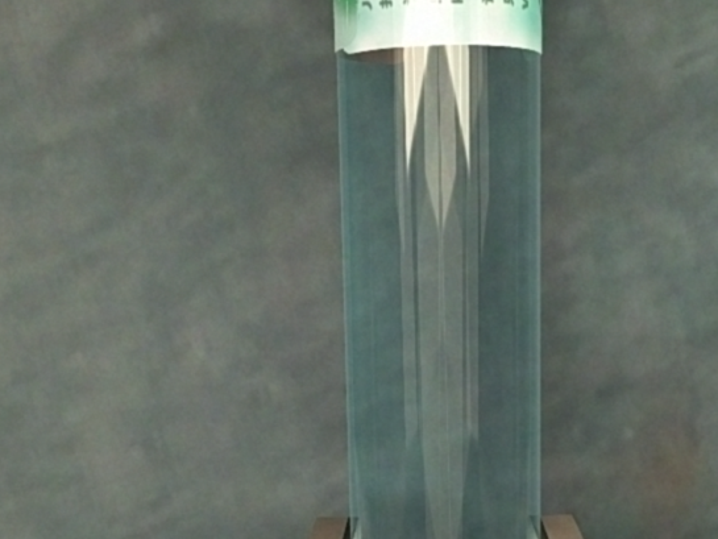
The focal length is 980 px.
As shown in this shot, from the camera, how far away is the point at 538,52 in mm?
131

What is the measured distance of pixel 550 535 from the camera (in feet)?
0.463

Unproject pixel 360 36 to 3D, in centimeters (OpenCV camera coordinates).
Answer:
(0.0, -3.0, 12.8)

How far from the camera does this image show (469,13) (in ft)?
0.404

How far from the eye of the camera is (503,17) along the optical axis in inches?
4.92

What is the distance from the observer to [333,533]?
0.145 metres

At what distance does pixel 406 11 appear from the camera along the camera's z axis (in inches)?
4.87

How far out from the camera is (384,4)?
12.5 centimetres

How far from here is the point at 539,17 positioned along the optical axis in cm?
13.1

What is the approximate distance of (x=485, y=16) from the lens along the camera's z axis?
12.4cm
